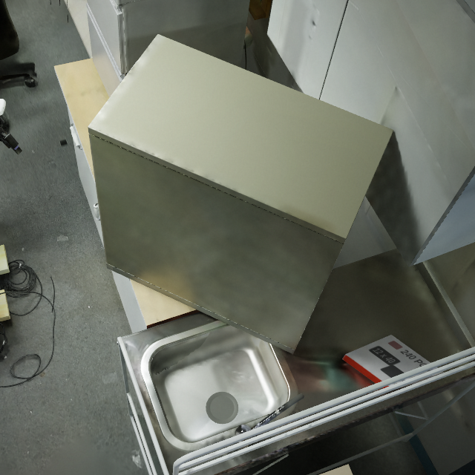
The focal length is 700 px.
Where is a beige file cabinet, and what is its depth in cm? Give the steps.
Position in the image: (243, 250)
Edge pixels: (88, 128), (344, 242)
Size in the image = √((344 − 88)² + (242 − 128)²) = 280 px
Real size ≈ 70.8 cm
Depth = focal length × real size / size in the image = 700 × 70.8 / 280 = 177.0 cm
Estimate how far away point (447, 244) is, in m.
1.999
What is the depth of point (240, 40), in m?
2.549
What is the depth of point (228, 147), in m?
1.781
